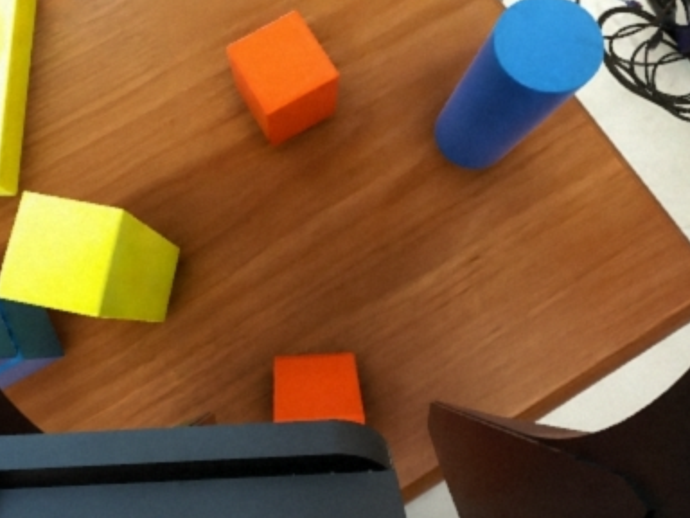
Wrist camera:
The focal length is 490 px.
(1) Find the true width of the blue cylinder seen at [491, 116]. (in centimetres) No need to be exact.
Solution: roughly 3 centimetres
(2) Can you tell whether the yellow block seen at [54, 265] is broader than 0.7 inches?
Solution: yep
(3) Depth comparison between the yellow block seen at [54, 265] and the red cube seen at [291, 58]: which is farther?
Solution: the red cube
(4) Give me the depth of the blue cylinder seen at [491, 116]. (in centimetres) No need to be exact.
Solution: roughly 15 centimetres
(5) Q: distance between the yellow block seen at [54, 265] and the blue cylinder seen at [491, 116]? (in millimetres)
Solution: roughly 132 millimetres
